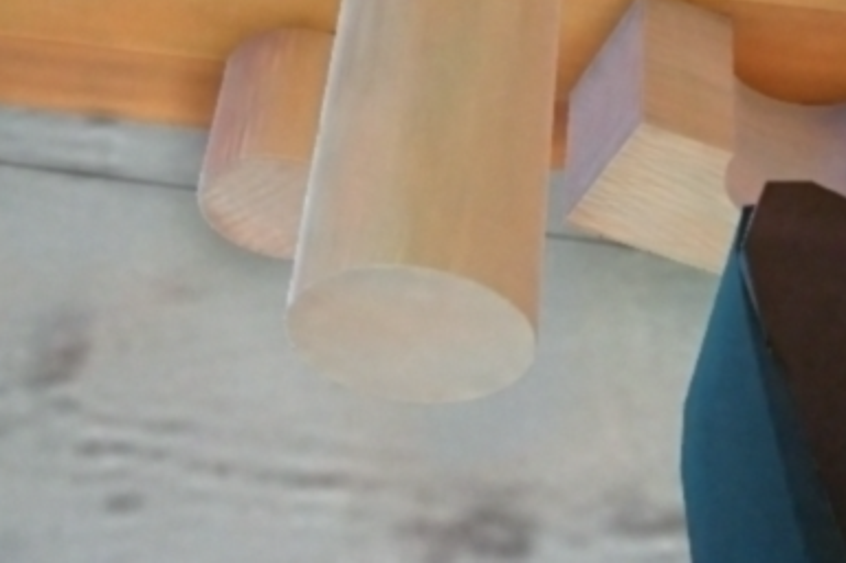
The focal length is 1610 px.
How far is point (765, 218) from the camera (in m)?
0.08
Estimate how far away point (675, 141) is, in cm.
24.3
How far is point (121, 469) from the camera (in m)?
0.26
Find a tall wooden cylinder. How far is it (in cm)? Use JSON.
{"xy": [482, 5], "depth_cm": 19.3}
